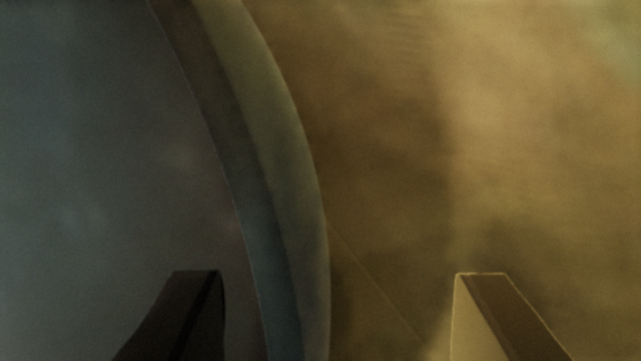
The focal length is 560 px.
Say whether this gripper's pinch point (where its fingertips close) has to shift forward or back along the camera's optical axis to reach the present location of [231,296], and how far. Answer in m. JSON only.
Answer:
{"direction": "forward", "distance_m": 0.037}

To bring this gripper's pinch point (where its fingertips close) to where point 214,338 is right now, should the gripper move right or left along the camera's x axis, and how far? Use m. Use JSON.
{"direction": "left", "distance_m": 0.017}

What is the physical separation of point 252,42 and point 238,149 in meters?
0.023

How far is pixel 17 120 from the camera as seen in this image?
13.9cm

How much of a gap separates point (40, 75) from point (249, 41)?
3.54 inches

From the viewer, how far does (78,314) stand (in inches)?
5.76

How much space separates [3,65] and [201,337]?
10.1cm

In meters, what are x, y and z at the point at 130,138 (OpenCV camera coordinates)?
(-0.044, -0.010, 0.129)

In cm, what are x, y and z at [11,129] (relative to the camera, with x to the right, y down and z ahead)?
(-7.8, -1.3, 14.1)

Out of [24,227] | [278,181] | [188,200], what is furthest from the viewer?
[24,227]

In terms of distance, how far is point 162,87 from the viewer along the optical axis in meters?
0.120

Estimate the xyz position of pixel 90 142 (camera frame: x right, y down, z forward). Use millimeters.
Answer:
(-55, -9, 134)

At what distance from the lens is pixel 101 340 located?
0.144 metres

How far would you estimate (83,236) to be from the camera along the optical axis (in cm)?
14.2

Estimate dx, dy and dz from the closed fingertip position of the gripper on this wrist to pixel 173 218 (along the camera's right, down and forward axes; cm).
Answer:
(-3.7, -1.3, 4.4)

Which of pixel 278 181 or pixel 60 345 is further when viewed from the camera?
pixel 60 345

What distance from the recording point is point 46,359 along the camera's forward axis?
5.87 inches

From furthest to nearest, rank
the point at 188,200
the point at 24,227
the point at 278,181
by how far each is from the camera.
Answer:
the point at 24,227 > the point at 188,200 > the point at 278,181

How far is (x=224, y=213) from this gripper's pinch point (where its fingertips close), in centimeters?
4.5

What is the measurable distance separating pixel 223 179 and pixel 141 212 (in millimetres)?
28

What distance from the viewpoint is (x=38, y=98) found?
0.444 ft

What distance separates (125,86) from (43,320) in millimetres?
71

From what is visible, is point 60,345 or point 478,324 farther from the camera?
point 60,345

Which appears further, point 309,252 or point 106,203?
point 106,203

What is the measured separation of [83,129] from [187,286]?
7.5 cm

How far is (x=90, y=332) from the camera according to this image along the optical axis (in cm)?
14.5

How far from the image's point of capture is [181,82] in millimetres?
116
